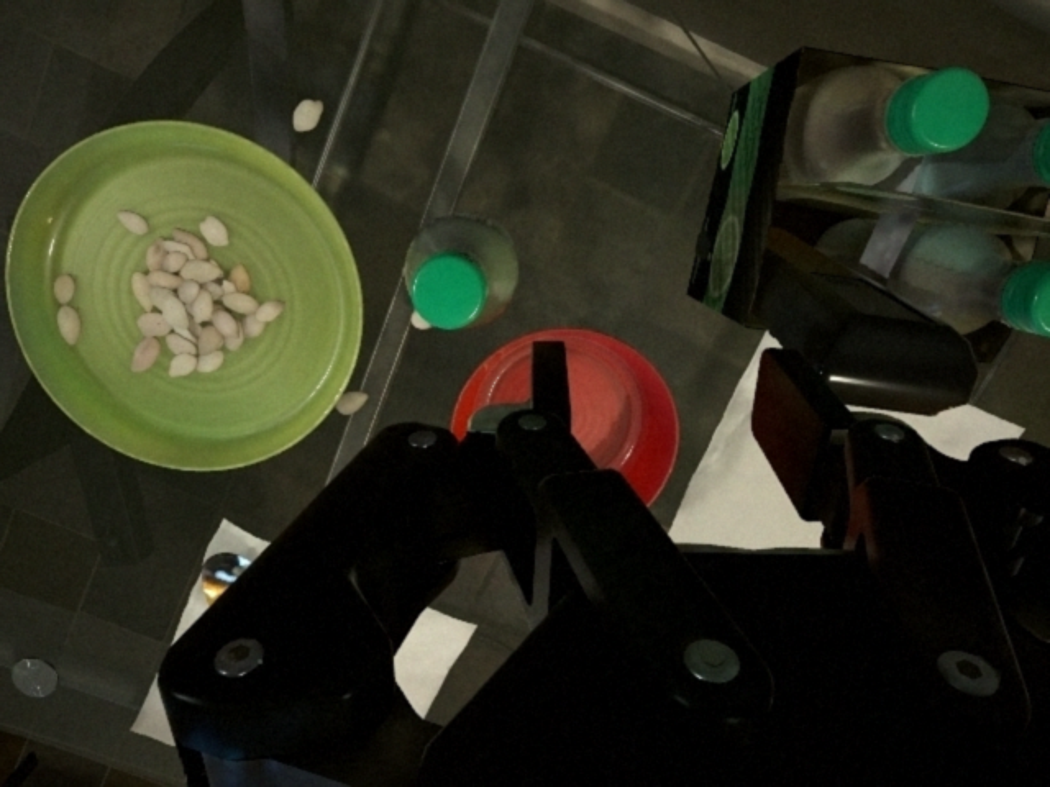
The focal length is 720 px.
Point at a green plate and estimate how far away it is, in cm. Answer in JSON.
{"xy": [263, 384], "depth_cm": 41.2}
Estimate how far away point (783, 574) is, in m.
0.09
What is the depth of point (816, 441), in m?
0.13
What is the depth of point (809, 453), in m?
0.14
